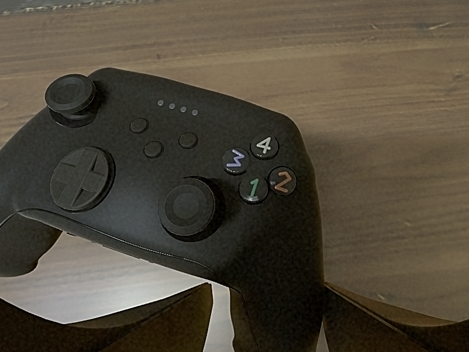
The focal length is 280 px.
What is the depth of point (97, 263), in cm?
18.7
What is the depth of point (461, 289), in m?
0.187
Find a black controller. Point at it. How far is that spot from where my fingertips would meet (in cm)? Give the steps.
Where the fingertips would meet: pixel (263, 291), depth ≈ 11.8 cm
Black controller: pixel (185, 148), depth ≈ 10.7 cm
Forward = object depth - fingertip depth = 10.7 - 11.8 = -1.1 cm
Right of the fingertips ≈ -2.9 cm
Down from the fingertips ≈ -6.0 cm
Distance = √(forward² + right² + down²) = √((-1.1)² + (-2.9)² + (-6.0)²) = 6.8 cm
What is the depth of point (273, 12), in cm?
25.7
